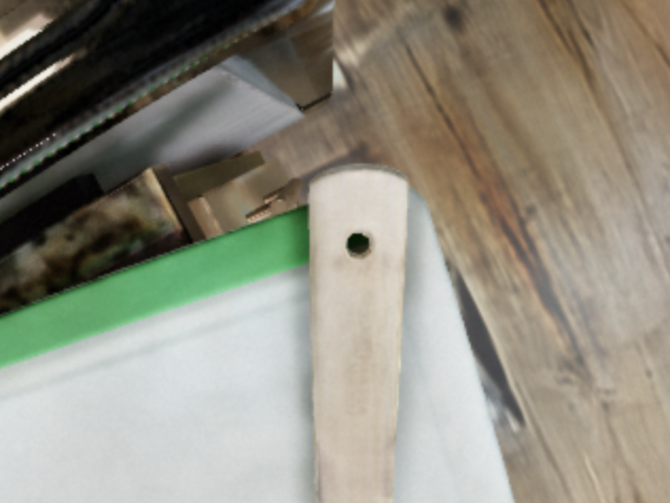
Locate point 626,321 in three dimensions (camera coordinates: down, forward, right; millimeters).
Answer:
(103, 1104, 442)

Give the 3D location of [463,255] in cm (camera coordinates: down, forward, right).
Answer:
(0.5, 108.7, 18.3)

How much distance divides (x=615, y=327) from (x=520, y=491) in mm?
297

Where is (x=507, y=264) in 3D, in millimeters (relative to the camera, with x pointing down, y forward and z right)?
(17, 1089, 249)

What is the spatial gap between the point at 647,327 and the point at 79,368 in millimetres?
1050

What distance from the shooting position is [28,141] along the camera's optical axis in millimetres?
153

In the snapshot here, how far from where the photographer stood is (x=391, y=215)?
0.20m

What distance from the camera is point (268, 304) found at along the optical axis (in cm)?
21.5

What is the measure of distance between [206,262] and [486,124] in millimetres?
901

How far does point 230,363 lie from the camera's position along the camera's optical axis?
217 millimetres

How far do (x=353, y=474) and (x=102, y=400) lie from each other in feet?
0.25

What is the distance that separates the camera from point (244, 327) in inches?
8.48

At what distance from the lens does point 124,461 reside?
0.22 m

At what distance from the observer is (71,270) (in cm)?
22.0

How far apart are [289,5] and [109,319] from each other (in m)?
0.11

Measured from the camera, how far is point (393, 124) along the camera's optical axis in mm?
1058

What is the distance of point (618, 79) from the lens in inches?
41.24
